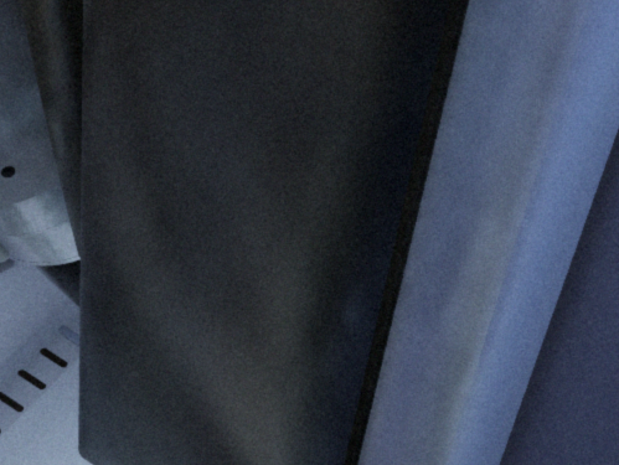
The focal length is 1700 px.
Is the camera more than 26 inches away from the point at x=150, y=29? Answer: No.
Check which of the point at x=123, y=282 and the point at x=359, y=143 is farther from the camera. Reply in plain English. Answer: Looks like the point at x=123, y=282.
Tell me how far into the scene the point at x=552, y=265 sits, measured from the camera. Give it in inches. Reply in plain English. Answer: Estimated at 16.0 inches.
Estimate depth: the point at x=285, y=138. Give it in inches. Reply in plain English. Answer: Roughly 16.7 inches from the viewpoint.
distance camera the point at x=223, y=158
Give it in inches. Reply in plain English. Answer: Maybe 17.5 inches.
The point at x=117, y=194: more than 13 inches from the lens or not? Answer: Yes.
